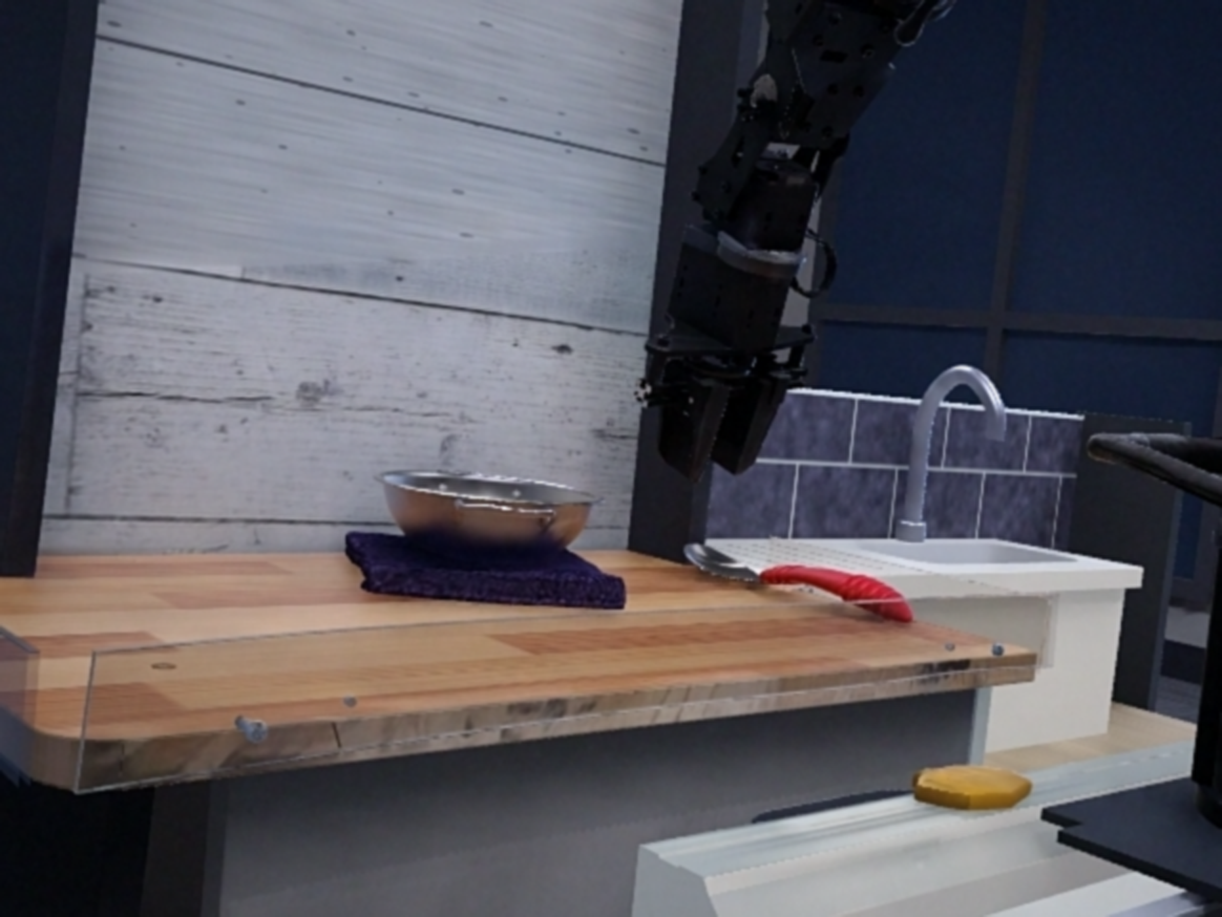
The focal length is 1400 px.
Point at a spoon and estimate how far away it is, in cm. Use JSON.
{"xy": [823, 577], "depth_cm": 63.0}
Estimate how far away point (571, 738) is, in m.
0.448
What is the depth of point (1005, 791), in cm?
33.6
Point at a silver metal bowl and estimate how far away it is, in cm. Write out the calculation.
Position in the image: (480, 526)
Endpoints: (388, 507), (581, 529)
Span in the image = √((581 − 388)² + (529 − 507)²) = 194 px
True span ≈ 8.1 cm
Distance = focal length × true span ÷ span in the image = 1400 × 8.1 ÷ 194 = 58.5 cm
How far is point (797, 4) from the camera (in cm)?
52.1
